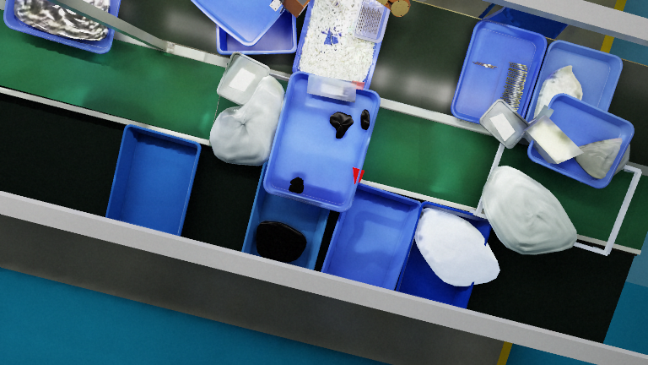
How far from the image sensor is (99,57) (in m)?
1.593

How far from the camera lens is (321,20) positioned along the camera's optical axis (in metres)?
1.576

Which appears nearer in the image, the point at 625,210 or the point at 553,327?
the point at 625,210

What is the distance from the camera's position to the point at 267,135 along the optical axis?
5.038 ft

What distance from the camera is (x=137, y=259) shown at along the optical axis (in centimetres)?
250.0

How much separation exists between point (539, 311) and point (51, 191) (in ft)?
6.974

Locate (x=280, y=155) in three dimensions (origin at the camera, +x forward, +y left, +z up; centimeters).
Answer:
(157.7, 17.0, 10.7)

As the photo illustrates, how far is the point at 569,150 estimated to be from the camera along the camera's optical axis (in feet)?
4.836

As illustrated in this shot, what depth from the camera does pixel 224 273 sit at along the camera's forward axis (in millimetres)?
2511

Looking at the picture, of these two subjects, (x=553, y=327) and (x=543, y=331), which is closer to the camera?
(x=543, y=331)

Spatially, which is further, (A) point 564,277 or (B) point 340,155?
(A) point 564,277

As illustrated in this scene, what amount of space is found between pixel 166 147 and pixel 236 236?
467 millimetres

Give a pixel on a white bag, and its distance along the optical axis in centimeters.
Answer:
(534,216), 150.9 centimeters

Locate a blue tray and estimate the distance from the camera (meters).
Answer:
(331, 166), 1.584 meters

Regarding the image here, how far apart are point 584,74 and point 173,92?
1651mm

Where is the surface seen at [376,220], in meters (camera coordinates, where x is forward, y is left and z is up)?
(1.689, -0.221, -0.161)

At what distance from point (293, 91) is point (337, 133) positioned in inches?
9.17

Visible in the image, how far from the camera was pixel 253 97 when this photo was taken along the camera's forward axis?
58.51 inches

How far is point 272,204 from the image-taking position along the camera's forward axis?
168.0 centimetres
